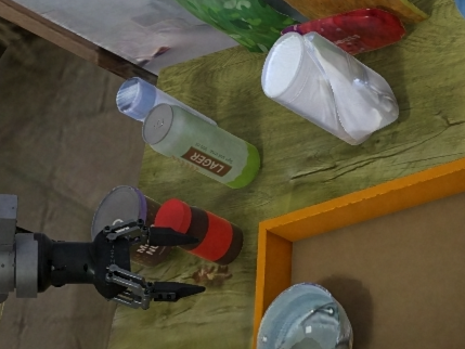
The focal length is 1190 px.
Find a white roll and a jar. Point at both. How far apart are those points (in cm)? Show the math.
White roll: at (335, 91), depth ≈ 138.4 cm
Jar: at (229, 244), depth ≈ 153.9 cm
Gap across the image ≈ 21.4 cm
Depth gap = 153.9 - 138.4 = 15.5 cm
Straight-line distance = sqrt(gap across the image^2 + depth gap^2) = sqrt(21.4^2 + 15.5^2) = 26.4 cm
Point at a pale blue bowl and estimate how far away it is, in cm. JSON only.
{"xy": [311, 318], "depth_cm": 140.0}
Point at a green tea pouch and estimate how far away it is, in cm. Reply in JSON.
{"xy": [258, 28], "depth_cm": 156.9}
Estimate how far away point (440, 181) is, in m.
1.30
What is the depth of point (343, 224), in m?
1.43
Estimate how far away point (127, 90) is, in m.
1.59
